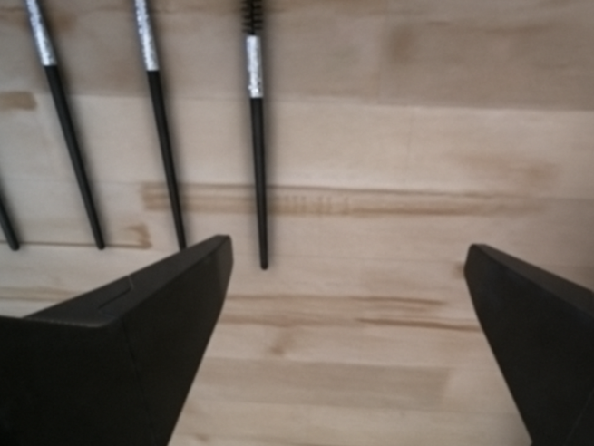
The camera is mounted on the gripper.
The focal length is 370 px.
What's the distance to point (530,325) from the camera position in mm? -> 74 mm
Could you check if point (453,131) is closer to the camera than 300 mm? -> yep
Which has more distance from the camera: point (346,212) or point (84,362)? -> point (346,212)
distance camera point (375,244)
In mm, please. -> 214 mm
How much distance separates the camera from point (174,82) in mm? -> 189 mm
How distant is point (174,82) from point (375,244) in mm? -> 137 mm
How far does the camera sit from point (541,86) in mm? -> 171 mm
